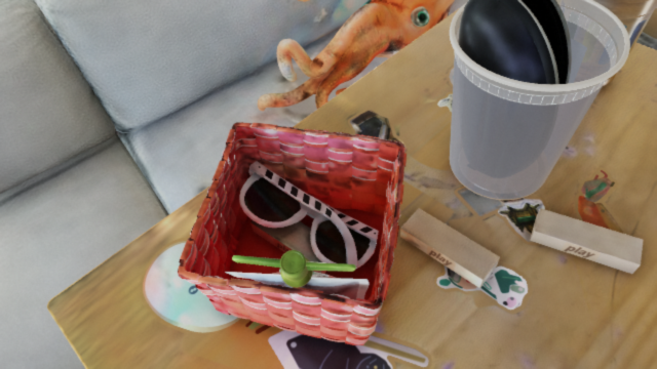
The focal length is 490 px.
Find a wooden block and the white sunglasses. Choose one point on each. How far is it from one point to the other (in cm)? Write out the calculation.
Wooden block: at (453, 242), depth ≈ 38.3 cm
White sunglasses: at (281, 209), depth ≈ 39.6 cm
Offset across the image ≈ 13.7 cm
Depth offset = 39.6 − 38.3 = 1.3 cm
Total distance = √(offset across the image² + depth offset²) = √(13.7² + 1.3²) = 13.8 cm
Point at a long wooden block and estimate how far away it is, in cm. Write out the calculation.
Location: (566, 232)
Opposite edges: (583, 257), (593, 224)
Span in pixels = √((593 − 583)² + (257 − 224)²) = 34 px
True span ≈ 2.7 cm
Depth = focal length × true span ÷ span in pixels = 490 × 2.7 ÷ 34 = 38.9 cm
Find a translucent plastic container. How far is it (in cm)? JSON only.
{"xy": [507, 136], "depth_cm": 35.4}
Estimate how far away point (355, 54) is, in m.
1.182
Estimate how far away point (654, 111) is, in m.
0.475
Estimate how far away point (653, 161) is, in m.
0.437
